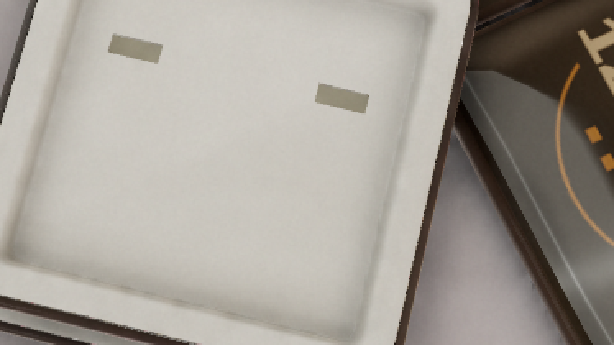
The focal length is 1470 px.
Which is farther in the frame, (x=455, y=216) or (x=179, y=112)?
(x=455, y=216)

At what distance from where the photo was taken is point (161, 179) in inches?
6.55

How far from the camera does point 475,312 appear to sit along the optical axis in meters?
0.188

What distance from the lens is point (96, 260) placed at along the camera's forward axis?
16.4cm

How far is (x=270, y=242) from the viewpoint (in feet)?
0.542

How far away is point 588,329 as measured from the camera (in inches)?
7.18

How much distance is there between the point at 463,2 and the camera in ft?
0.556

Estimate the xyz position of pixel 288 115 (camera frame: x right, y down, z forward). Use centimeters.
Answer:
(-0.2, -0.7, 16.9)

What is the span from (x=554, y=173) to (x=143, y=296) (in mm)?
57

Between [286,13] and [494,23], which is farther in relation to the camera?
[494,23]

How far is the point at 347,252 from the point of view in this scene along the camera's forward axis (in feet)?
0.543

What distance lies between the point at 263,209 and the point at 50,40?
0.031 meters

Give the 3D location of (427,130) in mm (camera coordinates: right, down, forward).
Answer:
(14, -5, 166)

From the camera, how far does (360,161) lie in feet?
0.551

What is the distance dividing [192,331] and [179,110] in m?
0.026

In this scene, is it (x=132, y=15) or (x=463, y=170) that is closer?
(x=132, y=15)
